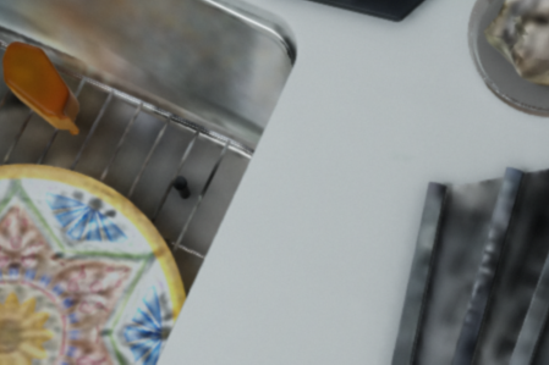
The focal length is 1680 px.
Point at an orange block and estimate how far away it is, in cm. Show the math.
Location: (33, 87)
Endpoints: (8, 45), (75, 134)
Size in pixels = √((75 - 8)² + (134 - 45)²) = 111 px
True size ≈ 8.8 cm
Distance = focal length × true size / size in pixels = 1680 × 8.8 / 111 = 133.2 cm
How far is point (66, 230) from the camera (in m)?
1.29
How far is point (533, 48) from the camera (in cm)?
104.5
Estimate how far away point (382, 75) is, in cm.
110.4
